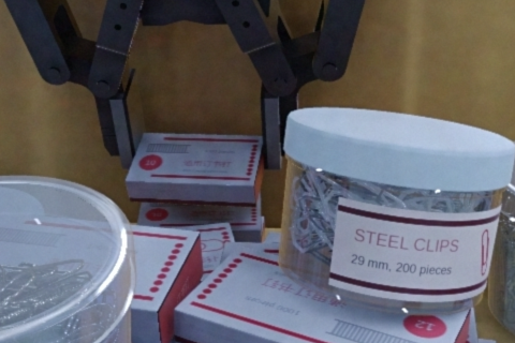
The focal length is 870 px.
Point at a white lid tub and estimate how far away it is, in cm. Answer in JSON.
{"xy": [428, 247], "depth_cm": 21.1}
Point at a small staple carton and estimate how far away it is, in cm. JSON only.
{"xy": [223, 168], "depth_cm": 33.5}
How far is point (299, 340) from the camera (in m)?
0.214
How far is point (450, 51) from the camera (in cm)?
34.9
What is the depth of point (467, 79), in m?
0.352
